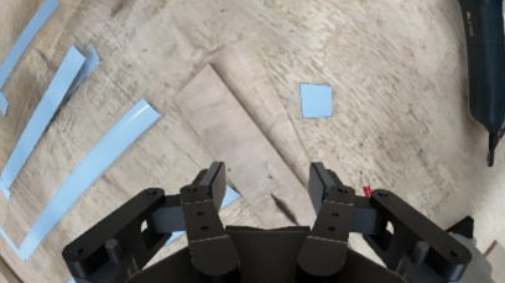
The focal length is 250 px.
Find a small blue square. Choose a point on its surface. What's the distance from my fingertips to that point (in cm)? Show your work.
Where the fingertips would meet: pixel (267, 178), depth ≈ 15.2 cm
Small blue square: pixel (315, 105), depth ≈ 28.1 cm
Forward = object depth - fingertip depth = 28.1 - 15.2 = 12.9 cm
Right of the fingertips ≈ 5.8 cm
Down from the fingertips ≈ -5.6 cm
Distance = √(forward² + right² + down²) = √(12.9² + 5.8² + (-5.6)²) = 15.2 cm
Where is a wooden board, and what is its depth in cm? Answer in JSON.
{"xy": [228, 129], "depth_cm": 27.5}
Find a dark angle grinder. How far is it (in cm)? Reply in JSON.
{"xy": [483, 27], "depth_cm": 20.0}
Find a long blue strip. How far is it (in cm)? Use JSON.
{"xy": [68, 190], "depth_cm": 31.9}
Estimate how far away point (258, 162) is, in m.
0.281
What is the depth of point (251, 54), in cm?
27.5
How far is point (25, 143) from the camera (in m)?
0.309
